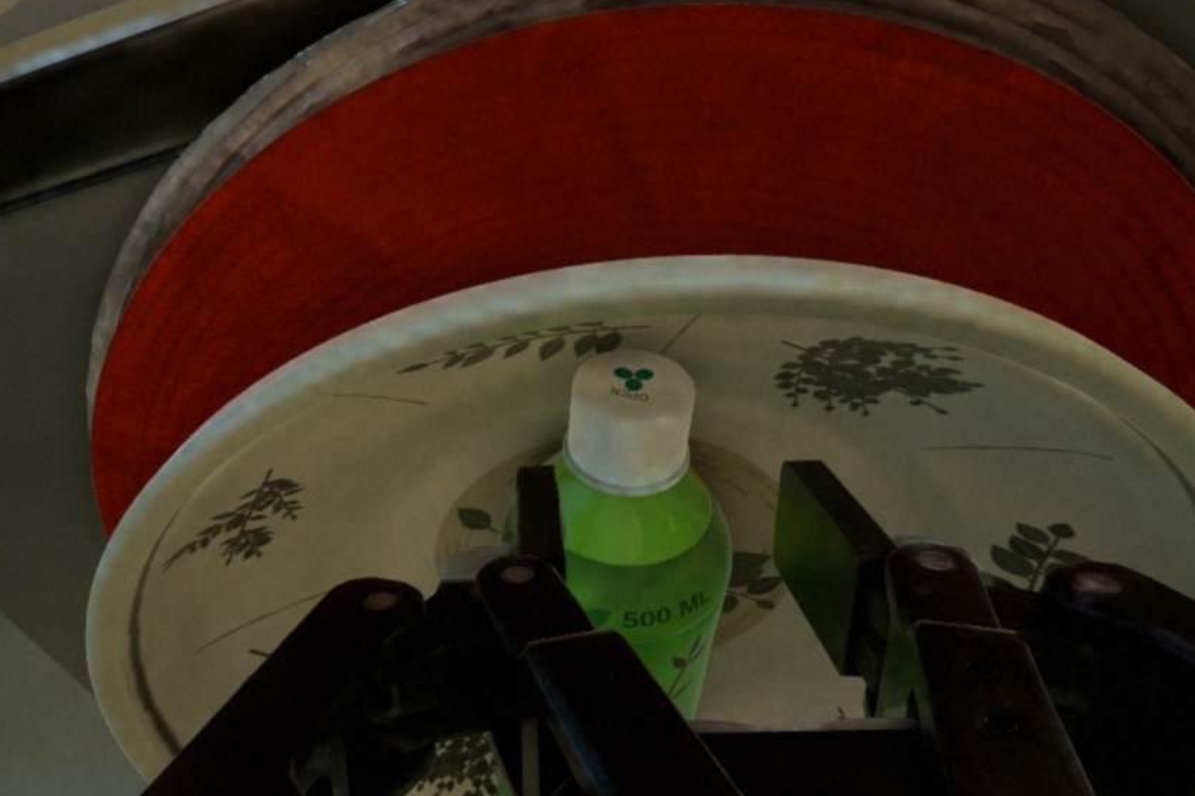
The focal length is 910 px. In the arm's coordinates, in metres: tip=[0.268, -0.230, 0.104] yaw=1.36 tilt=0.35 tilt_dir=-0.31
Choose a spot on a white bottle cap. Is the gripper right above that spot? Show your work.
White bottle cap: at (634, 427)
Going straight down, the gripper lands at: (634, 318)
Error right in the picture: about -0.001 m
Error up in the picture: about -0.015 m
Picture right, in the arm's axes = (cos(yaw), sin(yaw)) = (cos(1.36), sin(1.36)) = (0.209, 0.978)
Picture up, in the arm's axes = (-sin(yaw), cos(yaw)) = (-0.978, 0.209)
Move = error right * picture right + error up * picture up = -0.001 * (0.209, 0.978) + (-0.015) * (-0.978, 0.209) = (0.014, -0.004) m
New position = tip + move = (0.268, -0.230) + (0.014, -0.004) = (0.282, -0.234) m
Length of the move = sqrt(0.014^2 + (-0.004)^2) = 0.015 m
Lined up (within 0.02 m)? 0.015 < 0.02, so yes
